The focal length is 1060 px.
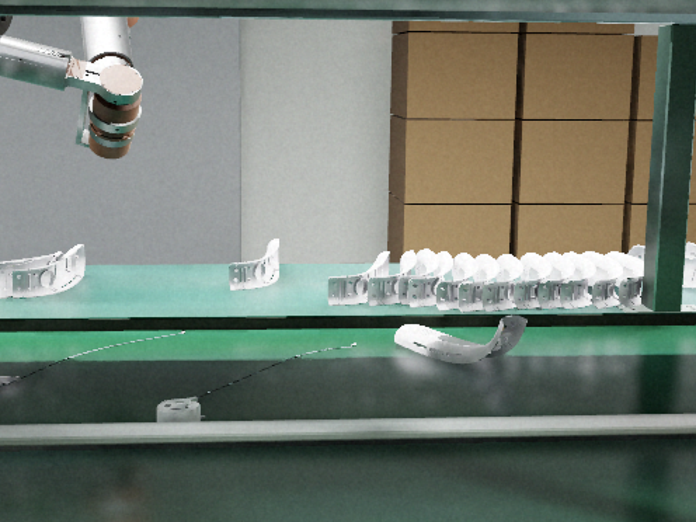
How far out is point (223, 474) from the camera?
0.934 metres

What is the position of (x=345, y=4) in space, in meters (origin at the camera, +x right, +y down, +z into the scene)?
(-0.003, -0.304, 1.257)

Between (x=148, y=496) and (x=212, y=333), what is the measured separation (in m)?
0.544

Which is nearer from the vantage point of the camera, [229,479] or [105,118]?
[229,479]

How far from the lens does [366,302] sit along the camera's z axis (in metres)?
1.532

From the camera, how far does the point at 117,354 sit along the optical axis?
1308 millimetres

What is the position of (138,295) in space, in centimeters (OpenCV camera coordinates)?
(-31.0, 5.1, 155.8)

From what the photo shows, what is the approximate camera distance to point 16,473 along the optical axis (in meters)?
0.927

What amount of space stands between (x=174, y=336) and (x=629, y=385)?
0.580m

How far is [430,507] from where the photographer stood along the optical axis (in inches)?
34.47

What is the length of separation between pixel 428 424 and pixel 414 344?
1.020 feet

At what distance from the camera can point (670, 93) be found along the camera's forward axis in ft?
4.733

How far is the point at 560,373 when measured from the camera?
1.259 metres

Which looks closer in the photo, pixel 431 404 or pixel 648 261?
pixel 431 404

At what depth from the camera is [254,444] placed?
1029 mm

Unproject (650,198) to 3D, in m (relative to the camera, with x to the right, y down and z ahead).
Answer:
(0.423, -0.087, 1.503)

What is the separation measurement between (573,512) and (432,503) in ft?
0.372

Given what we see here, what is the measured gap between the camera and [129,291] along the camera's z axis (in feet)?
5.204

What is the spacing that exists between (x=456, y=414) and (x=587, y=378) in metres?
0.218

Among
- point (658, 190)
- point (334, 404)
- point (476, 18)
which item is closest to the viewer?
point (334, 404)

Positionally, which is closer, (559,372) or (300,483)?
(300,483)

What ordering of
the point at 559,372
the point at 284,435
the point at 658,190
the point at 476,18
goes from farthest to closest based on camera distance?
the point at 658,190, the point at 476,18, the point at 559,372, the point at 284,435

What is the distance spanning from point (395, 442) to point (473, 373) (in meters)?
0.238
